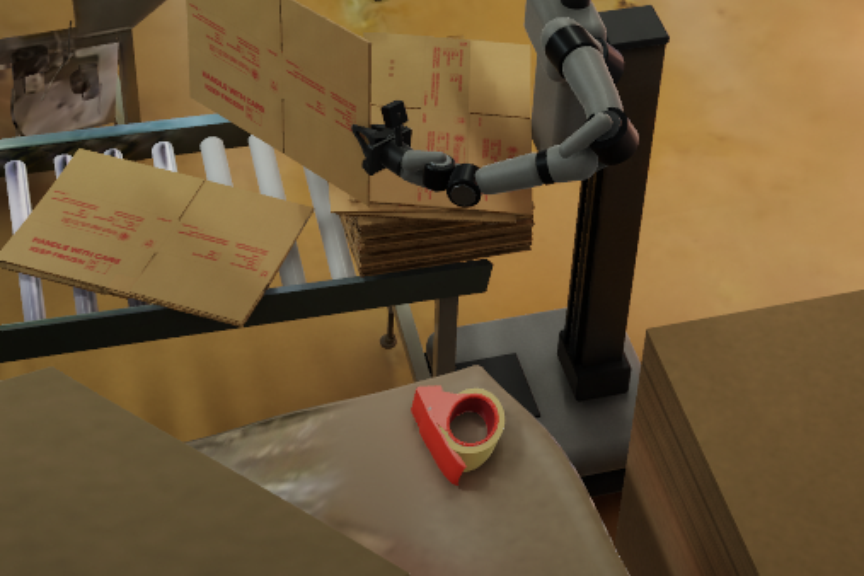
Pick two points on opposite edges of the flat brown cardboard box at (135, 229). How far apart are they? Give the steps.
True span ≈ 53.2 cm
Edge pixels: (37, 204), (279, 266)
Span in the image = sqrt((279 - 37)^2 + (266 - 204)^2) = 250 px
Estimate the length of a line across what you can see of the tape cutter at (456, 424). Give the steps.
True span ≈ 14.9 cm
Edge pixels: (425, 442), (499, 401)
Span in the image = sqrt((499 - 425)^2 + (442 - 401)^2) = 85 px
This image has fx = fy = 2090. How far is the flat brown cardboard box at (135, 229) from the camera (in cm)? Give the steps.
Depth = focal length * true span / span in the image = 2090 * 53.2 / 250 = 444.8 cm
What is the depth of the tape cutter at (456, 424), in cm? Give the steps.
Depth = focal length * true span / span in the image = 2090 * 14.9 / 85 = 366.4 cm
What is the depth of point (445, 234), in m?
4.16
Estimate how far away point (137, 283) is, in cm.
409.8
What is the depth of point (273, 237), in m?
4.22
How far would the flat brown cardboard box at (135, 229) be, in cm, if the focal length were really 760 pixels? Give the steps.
Depth = focal length * true span / span in the image = 760 * 53.2 / 250 = 161.7 cm
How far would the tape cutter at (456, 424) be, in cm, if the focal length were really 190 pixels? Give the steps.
Depth = focal length * true span / span in the image = 190 * 14.9 / 85 = 33.3 cm
